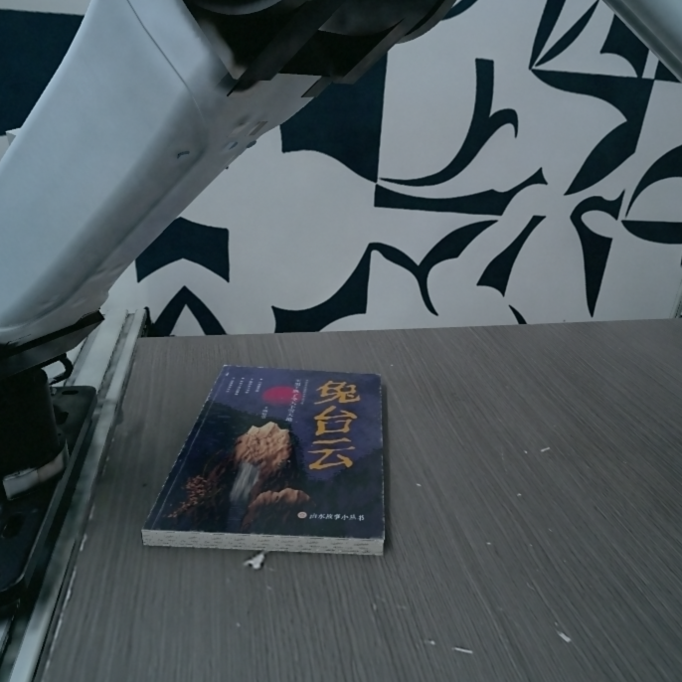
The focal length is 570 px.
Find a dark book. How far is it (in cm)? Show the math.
Pixel: (316, 430)
Edges: (178, 454), (382, 463)
Apparent span = sqrt((382 - 178)**2 + (463 - 454)**2) = 204 px
True span ~ 14.4 cm
Depth = focal length * true span / apparent span = 570 * 14.4 / 204 = 40.2 cm
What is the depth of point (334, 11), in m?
0.151
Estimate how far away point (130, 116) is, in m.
0.185
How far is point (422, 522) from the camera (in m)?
0.382
